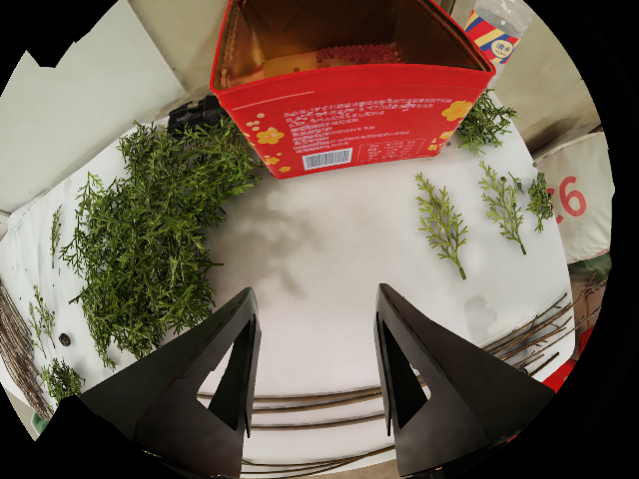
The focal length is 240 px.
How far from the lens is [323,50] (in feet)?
0.802

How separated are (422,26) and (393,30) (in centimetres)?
7.8

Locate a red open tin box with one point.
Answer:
[251,63]

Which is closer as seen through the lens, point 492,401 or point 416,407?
point 492,401

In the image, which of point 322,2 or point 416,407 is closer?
point 416,407

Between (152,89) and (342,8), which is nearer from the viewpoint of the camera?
(342,8)

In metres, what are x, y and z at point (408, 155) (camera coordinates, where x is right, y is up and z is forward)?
(0.086, 0.081, 0.212)

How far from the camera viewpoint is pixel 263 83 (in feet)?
0.342

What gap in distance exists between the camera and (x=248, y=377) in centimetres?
8.0

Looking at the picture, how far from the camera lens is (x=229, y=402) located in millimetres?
72

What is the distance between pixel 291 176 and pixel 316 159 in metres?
0.033

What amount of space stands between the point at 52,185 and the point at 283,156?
529 millimetres

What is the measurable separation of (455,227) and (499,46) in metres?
0.209

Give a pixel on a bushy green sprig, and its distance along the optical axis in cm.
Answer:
[129, 199], 19.7 cm

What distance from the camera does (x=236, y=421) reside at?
6.7 centimetres

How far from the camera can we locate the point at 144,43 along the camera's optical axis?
155 millimetres

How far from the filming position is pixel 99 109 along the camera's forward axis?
202 millimetres

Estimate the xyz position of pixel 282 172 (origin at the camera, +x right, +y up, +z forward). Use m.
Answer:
(-0.033, 0.060, 0.206)

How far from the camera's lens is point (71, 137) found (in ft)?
0.688
